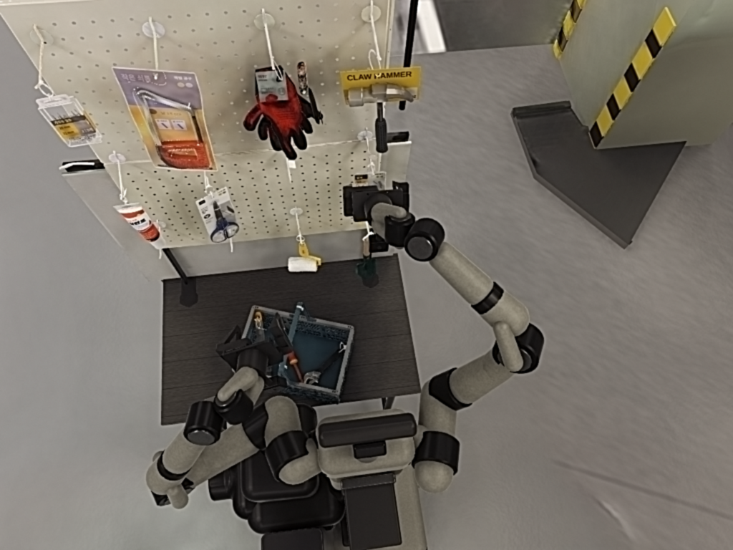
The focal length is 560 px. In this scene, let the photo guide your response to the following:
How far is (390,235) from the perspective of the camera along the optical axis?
1.046 meters

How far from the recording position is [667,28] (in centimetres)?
235.2

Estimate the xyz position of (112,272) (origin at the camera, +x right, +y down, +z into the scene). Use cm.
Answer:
(-123.4, -1.2, 272.8)

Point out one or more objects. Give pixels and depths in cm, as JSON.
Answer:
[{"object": "hacksaw", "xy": [180, 130], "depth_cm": 100.2}, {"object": "hammer", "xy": [405, 82], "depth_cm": 96.1}, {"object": "paint roller", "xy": [305, 264], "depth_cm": 156.6}]

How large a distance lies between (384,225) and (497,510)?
1731 mm

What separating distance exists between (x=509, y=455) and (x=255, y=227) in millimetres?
1584

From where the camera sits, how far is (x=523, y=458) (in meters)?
2.428

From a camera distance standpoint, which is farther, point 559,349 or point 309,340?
point 559,349

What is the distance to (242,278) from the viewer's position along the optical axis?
1.806 m

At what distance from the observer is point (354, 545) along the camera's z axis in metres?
1.165

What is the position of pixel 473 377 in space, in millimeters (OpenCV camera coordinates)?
(219, 209, 1150)

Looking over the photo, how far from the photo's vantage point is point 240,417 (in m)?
1.007

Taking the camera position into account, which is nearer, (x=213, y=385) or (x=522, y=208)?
(x=213, y=385)

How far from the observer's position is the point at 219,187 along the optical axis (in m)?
1.320

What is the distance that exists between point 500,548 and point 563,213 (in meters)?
1.646

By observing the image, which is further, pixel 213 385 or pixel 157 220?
pixel 213 385

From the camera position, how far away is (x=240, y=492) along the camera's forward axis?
1.475 meters

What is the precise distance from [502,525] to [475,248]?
4.197 feet
